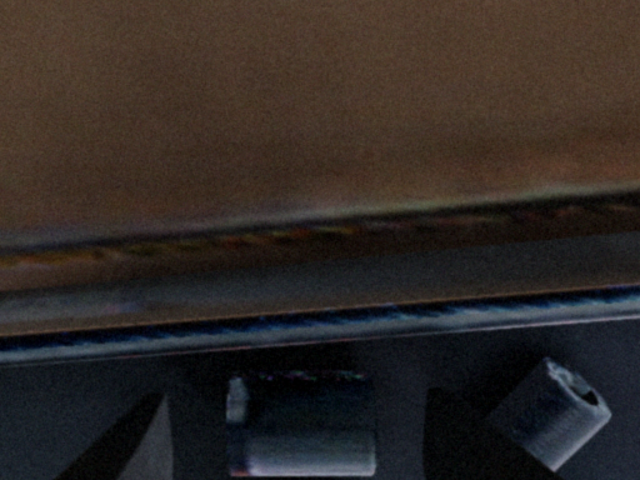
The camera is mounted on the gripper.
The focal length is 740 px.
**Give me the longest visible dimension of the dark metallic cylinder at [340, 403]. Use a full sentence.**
End to end, the dark metallic cylinder at [340, 403] spans about 22 millimeters.

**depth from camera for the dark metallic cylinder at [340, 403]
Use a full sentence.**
Along the camera's viewing axis, the dark metallic cylinder at [340, 403] is 109 millimeters out.

